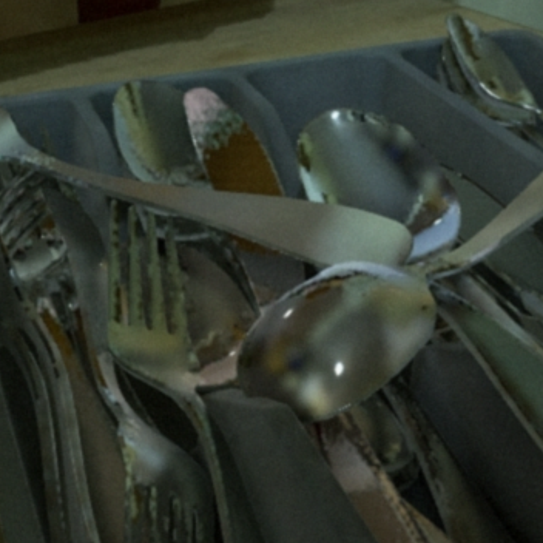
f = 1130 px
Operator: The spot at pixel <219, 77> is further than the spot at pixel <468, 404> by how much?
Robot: 0.142 meters
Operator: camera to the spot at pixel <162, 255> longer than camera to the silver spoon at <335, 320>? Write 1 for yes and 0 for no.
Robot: 1
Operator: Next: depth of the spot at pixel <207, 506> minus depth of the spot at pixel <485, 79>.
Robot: -0.181 meters
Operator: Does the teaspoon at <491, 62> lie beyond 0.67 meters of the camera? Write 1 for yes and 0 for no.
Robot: 0
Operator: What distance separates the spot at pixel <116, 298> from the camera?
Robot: 0.313 meters
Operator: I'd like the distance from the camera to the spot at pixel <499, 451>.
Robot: 0.274 meters
